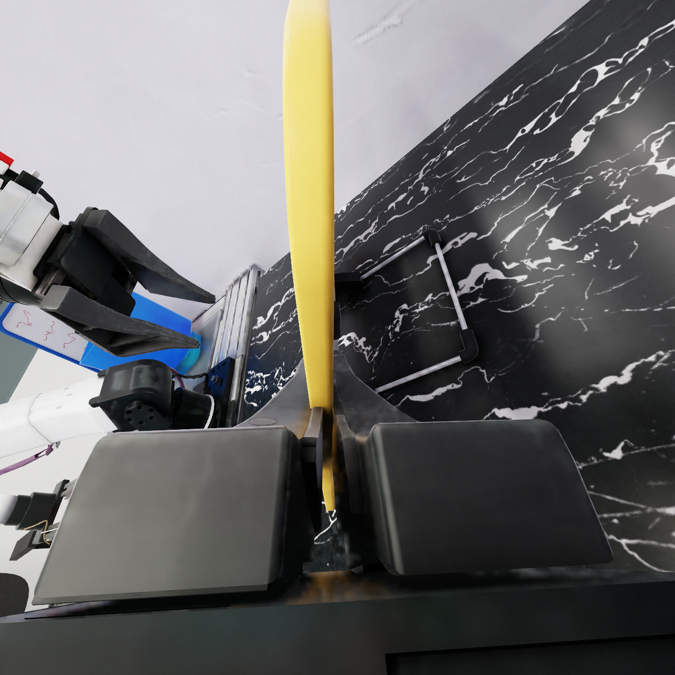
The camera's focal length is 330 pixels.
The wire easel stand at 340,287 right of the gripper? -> yes
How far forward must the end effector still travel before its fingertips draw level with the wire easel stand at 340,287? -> 0.192 m along the approach axis.
